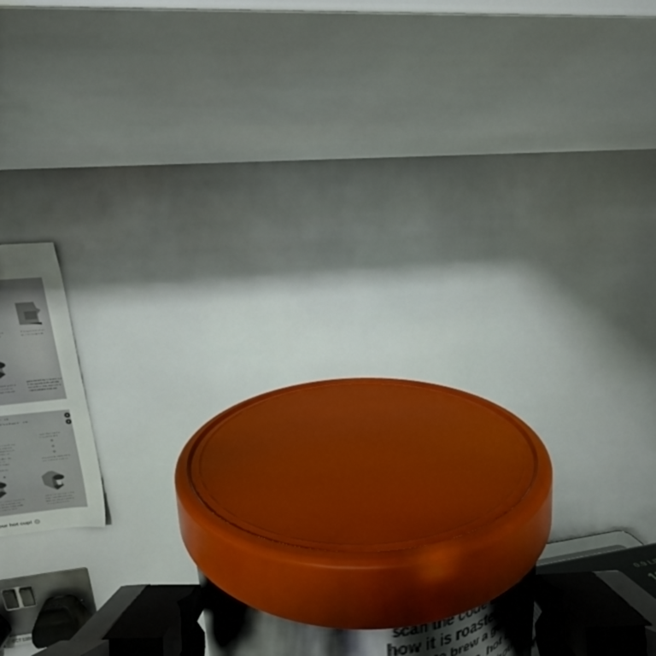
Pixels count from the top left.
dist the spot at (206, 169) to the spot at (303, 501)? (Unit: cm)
37.8 centimetres
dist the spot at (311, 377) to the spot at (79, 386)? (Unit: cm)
23.2 centimetres
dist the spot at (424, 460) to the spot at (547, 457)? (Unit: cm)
2.3 centimetres
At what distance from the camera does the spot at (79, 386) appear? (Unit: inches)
16.0 inches
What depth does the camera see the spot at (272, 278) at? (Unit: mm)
412 millimetres
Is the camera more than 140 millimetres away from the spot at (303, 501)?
No
